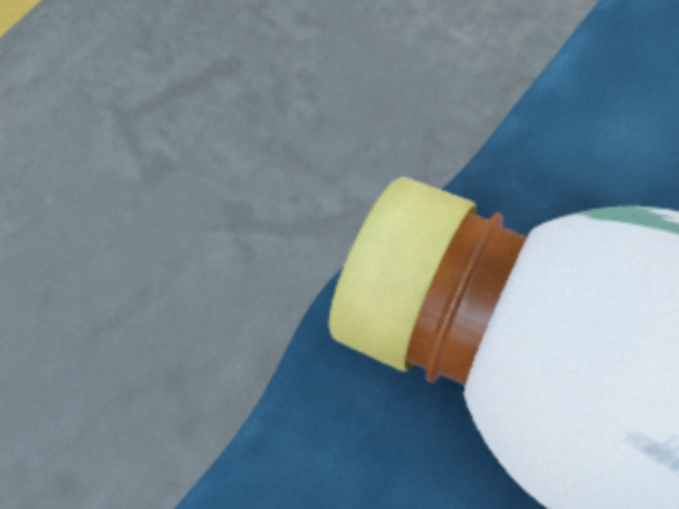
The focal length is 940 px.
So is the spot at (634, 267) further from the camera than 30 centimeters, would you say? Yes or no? No
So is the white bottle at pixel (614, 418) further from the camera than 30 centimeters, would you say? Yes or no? No
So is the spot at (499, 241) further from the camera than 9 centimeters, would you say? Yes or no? Yes
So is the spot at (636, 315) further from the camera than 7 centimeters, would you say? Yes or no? Yes
